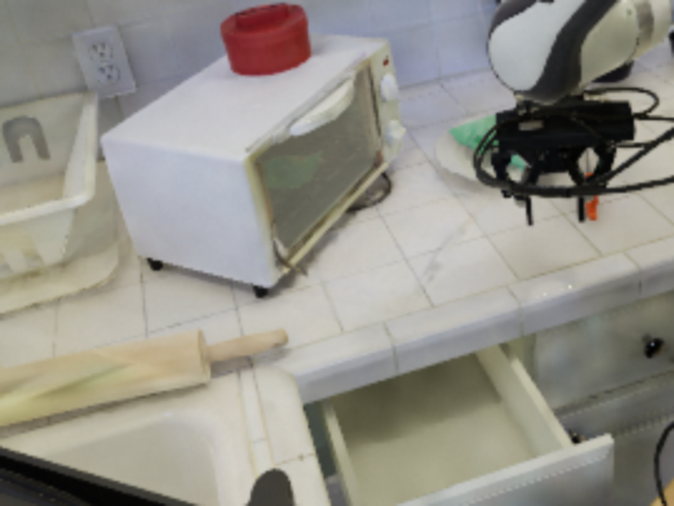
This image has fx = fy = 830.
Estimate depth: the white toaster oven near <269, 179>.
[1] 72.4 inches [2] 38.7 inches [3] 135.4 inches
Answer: 2
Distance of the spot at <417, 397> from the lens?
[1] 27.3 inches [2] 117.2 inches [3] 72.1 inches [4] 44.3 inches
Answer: 4
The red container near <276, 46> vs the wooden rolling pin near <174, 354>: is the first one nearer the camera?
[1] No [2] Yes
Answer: 1
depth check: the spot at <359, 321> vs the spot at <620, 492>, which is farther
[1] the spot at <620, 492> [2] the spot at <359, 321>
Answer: 1
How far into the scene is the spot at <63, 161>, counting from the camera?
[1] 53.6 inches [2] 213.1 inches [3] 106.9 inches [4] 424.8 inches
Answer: 1
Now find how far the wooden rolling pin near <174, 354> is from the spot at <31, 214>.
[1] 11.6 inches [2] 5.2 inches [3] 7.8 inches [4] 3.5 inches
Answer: 1
